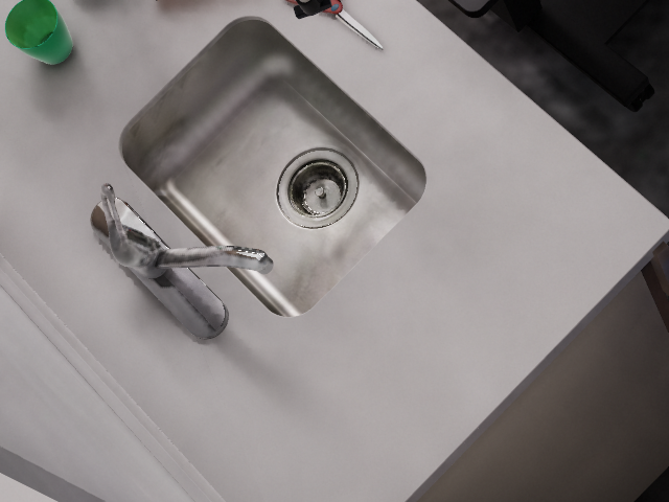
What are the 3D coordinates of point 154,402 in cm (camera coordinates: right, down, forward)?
(-22.6, 18.9, 241.7)

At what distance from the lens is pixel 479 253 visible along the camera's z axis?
2.357 m

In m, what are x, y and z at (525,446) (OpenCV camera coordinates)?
(0.249, 0.255, 2.518)

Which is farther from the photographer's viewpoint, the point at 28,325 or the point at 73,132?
the point at 73,132

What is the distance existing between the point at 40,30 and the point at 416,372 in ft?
2.411

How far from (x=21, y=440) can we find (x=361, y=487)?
28.86 inches

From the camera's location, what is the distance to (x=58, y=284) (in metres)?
2.510

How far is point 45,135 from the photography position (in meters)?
2.590

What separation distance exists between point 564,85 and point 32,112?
110.4 centimetres

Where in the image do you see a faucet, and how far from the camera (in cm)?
(260,266), 227.0 cm

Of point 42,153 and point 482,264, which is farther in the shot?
point 42,153

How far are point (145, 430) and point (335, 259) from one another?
16.26 inches

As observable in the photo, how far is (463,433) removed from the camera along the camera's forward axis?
7.508 ft

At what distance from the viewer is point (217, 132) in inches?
105.97

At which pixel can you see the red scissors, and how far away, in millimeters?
[373, 41], 2489 millimeters

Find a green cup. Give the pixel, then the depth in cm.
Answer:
(28, 30), 261.5 cm

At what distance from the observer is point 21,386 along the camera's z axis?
188.9 cm

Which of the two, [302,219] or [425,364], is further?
[302,219]

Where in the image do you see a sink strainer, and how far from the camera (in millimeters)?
(316, 189), 2637 millimeters

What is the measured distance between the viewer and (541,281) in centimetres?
232.2

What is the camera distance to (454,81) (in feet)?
8.015
